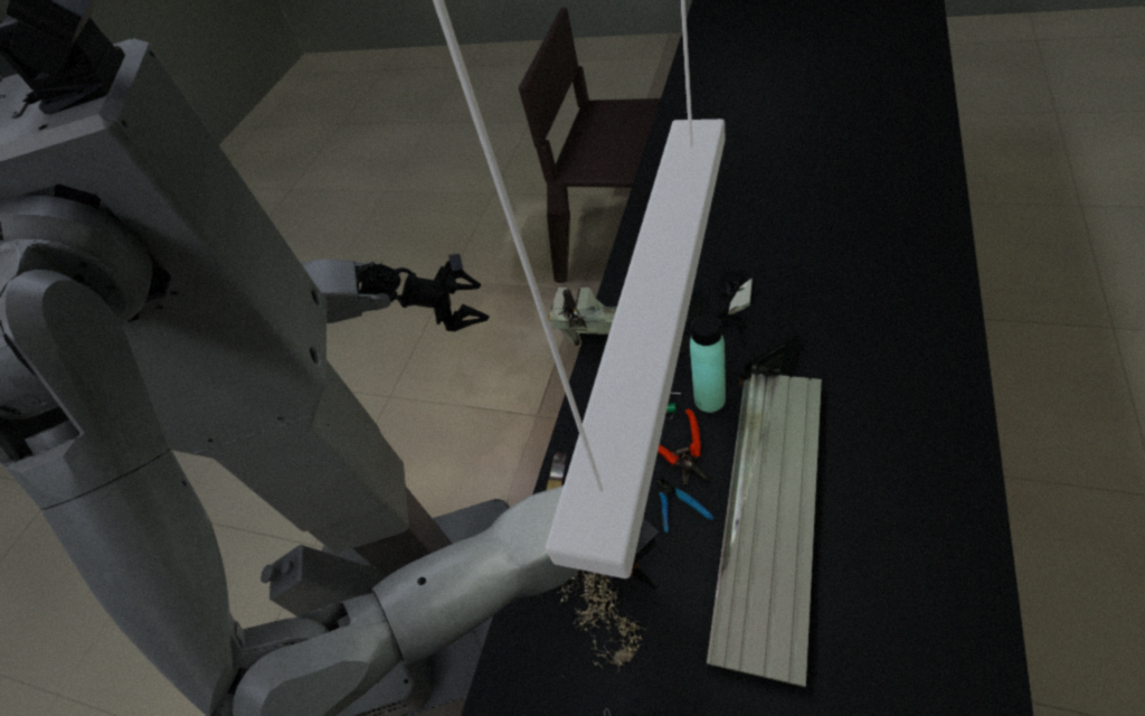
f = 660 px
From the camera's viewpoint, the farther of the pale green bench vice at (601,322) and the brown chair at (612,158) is the brown chair.
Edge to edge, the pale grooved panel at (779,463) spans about 14cm.
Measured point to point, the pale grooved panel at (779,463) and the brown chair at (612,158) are 157cm apart.
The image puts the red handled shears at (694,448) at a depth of 123cm.
